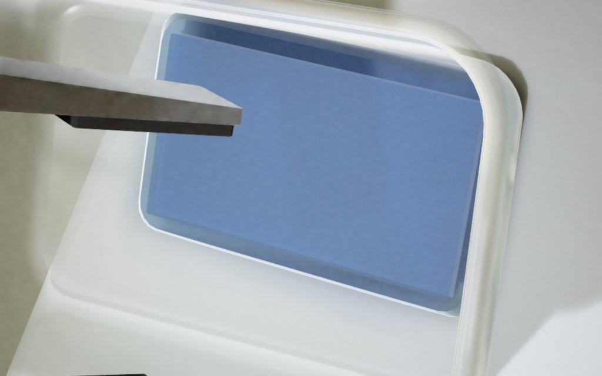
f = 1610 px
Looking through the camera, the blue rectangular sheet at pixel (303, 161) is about 17.1 inches away.
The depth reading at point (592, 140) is 16.1 inches.
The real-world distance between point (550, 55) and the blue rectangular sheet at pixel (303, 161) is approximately 2.8 inches.
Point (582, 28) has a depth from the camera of 16.0 inches.
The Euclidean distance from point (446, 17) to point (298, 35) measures 1.7 inches.
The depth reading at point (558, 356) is 16.5 inches.
